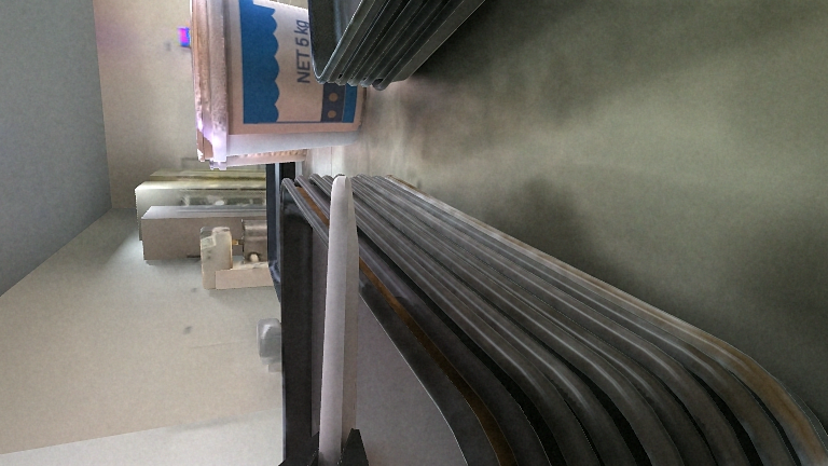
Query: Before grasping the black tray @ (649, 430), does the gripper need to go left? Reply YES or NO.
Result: NO.
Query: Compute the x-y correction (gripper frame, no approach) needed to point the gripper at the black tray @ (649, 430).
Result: 68mm right, then 15mm down.
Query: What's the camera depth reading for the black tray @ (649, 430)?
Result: About 112mm.
